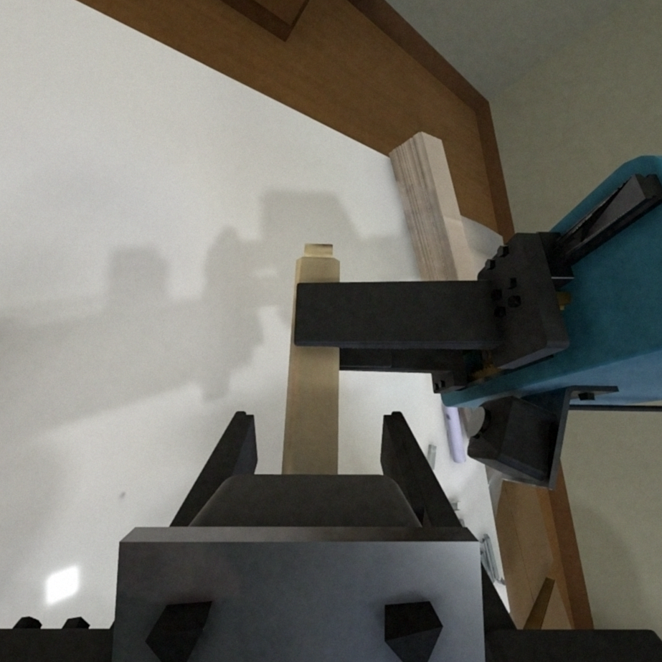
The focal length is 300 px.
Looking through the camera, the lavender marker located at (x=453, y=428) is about 0.37 m away.
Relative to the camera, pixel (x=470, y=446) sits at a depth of 0.12 m.
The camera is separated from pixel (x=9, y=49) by 0.17 m.
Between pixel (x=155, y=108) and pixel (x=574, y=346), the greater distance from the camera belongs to pixel (x=155, y=108).
